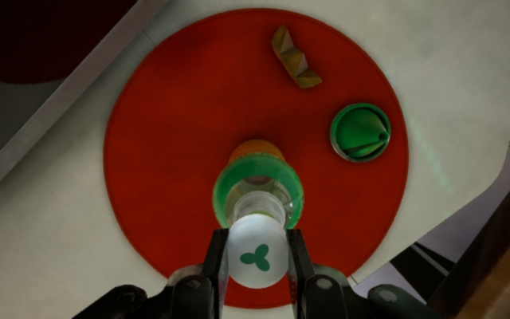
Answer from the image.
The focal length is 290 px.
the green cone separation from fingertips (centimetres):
22.0
